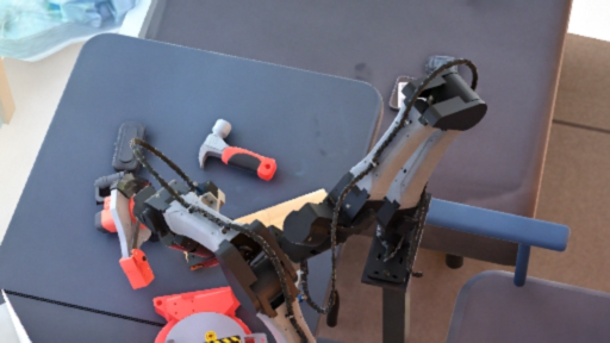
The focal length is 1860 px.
1. Depth reading at the spot at pixel (562,315)? Answer in meters. A rough figure will do.
Around 3.6m
2. how far away is the spot at pixel (560,101) from the camera in this shot
Answer in meters. A rough figure will do.
Around 4.4m
3. If you measured straight from the spot at pixel (562,315) to the spot at pixel (294,82) with a ruler, what would you get? Answer in meters. A rough figure will do.
Around 0.7m
4. Let me know the depth of the spot at pixel (328,23). Answer in meters. A rough figure will do.
Around 4.0m
